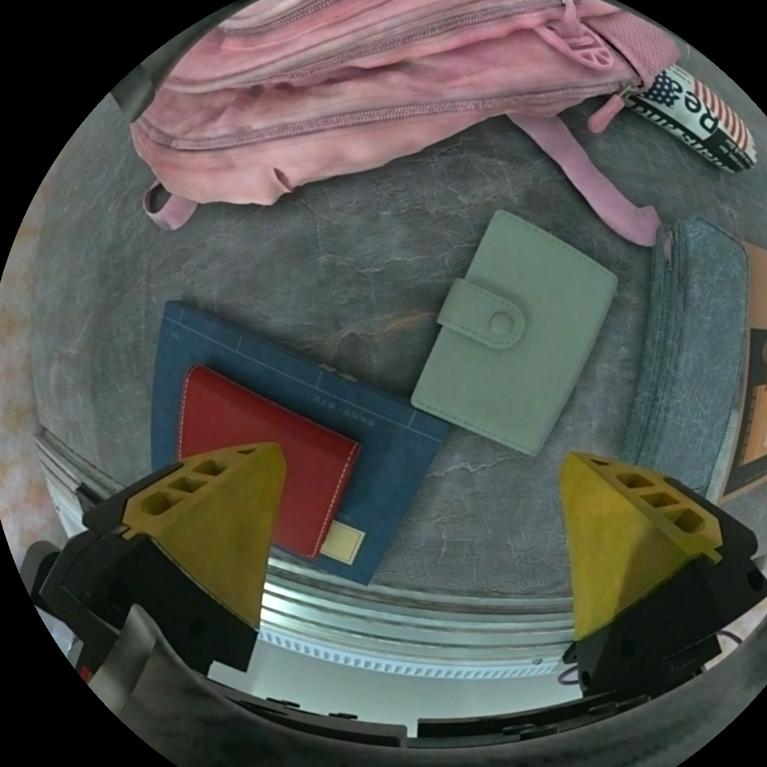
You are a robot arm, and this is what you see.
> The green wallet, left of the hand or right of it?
right
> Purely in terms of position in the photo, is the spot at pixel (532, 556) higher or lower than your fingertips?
Lower.
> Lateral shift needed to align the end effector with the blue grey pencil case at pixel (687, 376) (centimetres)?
13.1 to the right
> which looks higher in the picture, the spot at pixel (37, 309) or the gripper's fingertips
The spot at pixel (37, 309).
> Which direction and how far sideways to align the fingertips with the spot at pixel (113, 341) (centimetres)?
25.2 to the left
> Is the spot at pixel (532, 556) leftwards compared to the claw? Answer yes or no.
No.
